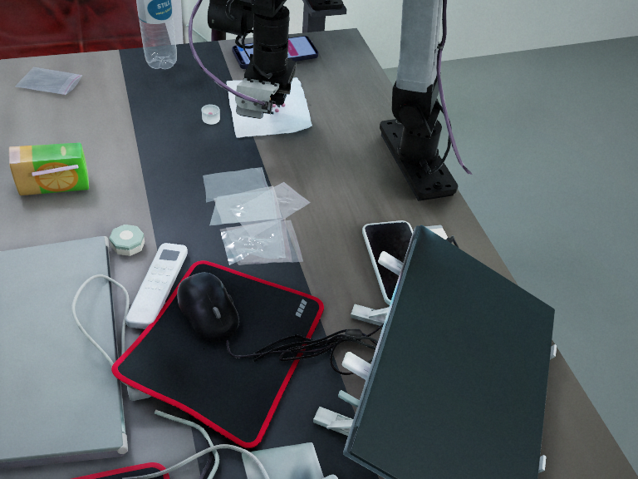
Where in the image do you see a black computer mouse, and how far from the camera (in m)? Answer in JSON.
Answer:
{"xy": [198, 307], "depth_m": 0.959}

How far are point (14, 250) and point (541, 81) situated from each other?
2.375 metres

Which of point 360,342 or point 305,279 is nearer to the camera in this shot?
point 360,342

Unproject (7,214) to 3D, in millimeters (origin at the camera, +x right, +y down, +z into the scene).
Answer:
(-473, -38, 1109)

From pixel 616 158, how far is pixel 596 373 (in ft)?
3.198

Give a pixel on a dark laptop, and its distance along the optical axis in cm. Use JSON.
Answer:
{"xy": [444, 336], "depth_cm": 88.5}

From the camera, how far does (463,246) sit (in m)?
1.124

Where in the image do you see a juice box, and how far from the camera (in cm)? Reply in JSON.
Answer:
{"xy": [59, 165], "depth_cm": 110.9}

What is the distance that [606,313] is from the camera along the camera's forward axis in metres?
2.064

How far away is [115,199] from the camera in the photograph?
3.761 ft

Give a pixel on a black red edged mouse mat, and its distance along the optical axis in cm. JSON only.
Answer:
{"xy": [215, 388], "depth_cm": 90.9}

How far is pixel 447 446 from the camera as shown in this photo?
2.607 feet

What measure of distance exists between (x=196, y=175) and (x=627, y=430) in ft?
4.166

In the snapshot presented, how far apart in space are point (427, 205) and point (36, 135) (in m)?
0.672

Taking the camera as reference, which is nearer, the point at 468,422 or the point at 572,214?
the point at 468,422

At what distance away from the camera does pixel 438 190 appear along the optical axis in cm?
117.5

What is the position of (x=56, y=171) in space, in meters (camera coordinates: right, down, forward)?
(-0.398, -0.103, 1.110)

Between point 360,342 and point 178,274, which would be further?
point 178,274

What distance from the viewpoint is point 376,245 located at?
1.098m

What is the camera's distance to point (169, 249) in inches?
41.72

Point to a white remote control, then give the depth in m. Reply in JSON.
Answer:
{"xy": [163, 260], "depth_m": 1.043}

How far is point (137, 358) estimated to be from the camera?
905mm

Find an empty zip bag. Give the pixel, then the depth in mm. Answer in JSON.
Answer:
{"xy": [231, 244], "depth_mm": 1086}
